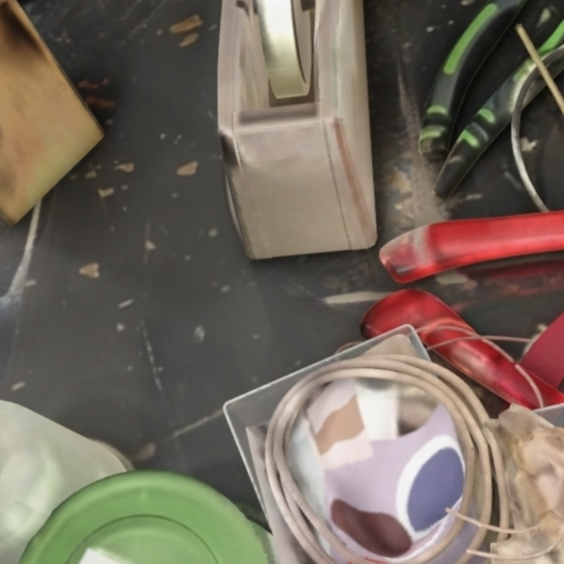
[request] What depth would a depth sensor at the camera report for the grey tape dispenser @ (291, 70) (metres)?
[reply] 0.499 m
[request] Tell me: pixel (146, 2) or pixel (314, 198), which is nearer the camera?
[reply] pixel (314, 198)
[request] If I'm looking through this camera, how far away is pixel (521, 395) (metres)?
[reply] 0.500 m
[request] Compared with pixel (550, 563), is pixel (127, 186) farther from the camera?
[reply] yes
[request] How much is the distance from the grey tape dispenser @ (291, 70) to pixel (146, 2) (metres)?
[reply] 0.156 m
[request] What distance is pixel (331, 169) from the camera at (metres)?
[reply] 0.486 m
